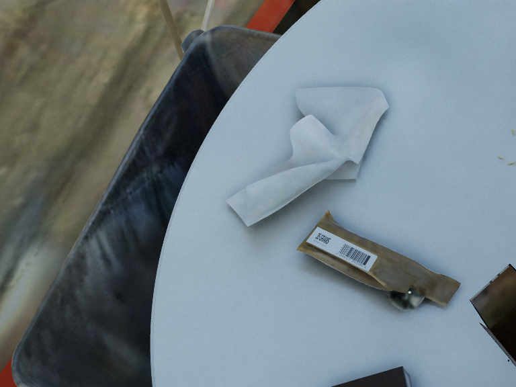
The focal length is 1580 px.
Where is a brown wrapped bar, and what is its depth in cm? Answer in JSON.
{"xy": [388, 277], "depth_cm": 131.1}
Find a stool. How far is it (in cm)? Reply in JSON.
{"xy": [175, 36], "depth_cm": 238.6}
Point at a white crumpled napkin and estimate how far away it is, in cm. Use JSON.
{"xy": [338, 150], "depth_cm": 139.8}
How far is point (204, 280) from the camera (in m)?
1.401
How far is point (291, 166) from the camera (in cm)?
139.7
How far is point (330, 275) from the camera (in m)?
1.356
